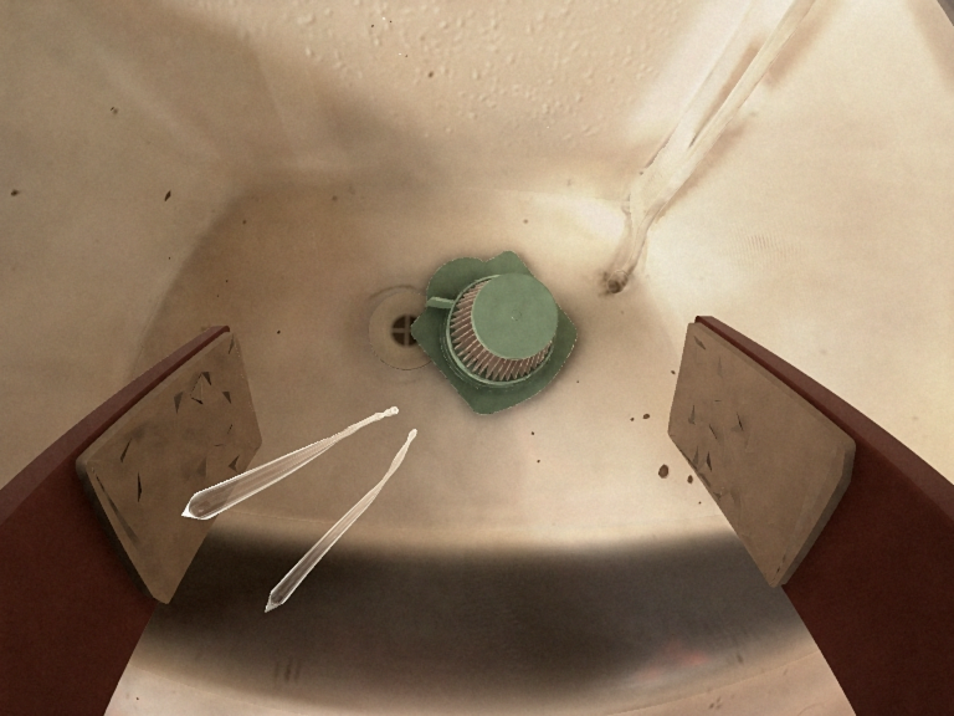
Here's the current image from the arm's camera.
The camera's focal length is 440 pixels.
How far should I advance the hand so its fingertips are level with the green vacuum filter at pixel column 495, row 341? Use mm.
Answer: Estimated 122 mm.
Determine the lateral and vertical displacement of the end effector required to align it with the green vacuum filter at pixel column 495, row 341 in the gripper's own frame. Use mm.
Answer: It's 15 mm to the right and 39 mm down.
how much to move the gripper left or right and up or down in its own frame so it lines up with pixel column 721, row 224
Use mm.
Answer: Aligning the claw with pixel column 721, row 224 in the tool frame takes 141 mm to the right and 19 mm up.
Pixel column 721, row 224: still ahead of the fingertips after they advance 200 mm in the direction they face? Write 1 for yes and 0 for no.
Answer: 0
